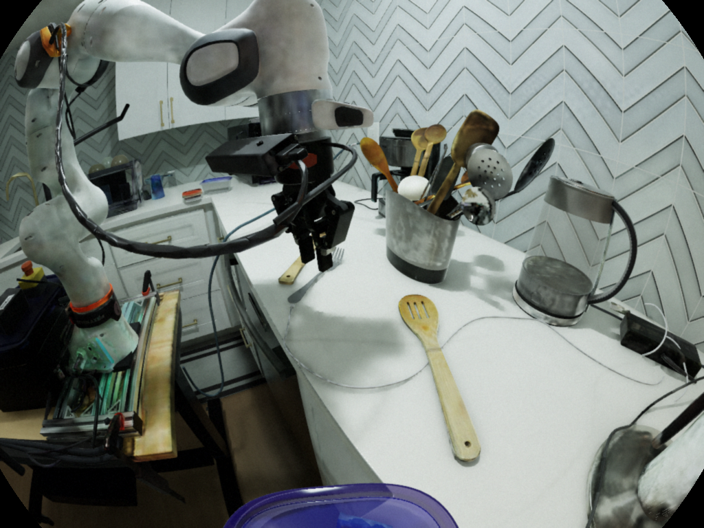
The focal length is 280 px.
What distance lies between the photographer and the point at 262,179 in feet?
4.350

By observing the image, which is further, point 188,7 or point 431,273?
point 188,7

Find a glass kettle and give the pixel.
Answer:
[556, 277]

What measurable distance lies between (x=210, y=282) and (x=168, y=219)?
2.237 ft

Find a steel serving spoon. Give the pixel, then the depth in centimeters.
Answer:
[474, 210], 41.9 centimeters

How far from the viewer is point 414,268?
521 mm

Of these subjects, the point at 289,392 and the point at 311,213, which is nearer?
the point at 311,213

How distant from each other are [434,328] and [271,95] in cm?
37.1

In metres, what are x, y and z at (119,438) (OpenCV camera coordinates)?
(-0.452, 0.341, 0.336)

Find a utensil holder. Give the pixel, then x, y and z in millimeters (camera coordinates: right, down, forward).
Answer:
(425, 239), at (128, -43, 478)

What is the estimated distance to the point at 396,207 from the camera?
1.693 ft

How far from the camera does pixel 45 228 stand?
0.273 m

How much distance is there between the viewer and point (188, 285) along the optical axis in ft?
4.304

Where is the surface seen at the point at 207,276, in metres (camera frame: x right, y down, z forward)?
(-0.765, 0.068, 1.357)

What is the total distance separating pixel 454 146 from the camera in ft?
1.436

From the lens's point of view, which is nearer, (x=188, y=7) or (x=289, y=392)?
(x=289, y=392)

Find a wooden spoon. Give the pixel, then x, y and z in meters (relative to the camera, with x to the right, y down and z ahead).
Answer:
(435, 133), at (0.196, -0.306, 0.591)

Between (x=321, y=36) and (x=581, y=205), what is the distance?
417 mm

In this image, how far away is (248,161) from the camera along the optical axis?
0.216m

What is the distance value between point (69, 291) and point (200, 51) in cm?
53.8

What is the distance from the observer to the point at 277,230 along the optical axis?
0.583 ft
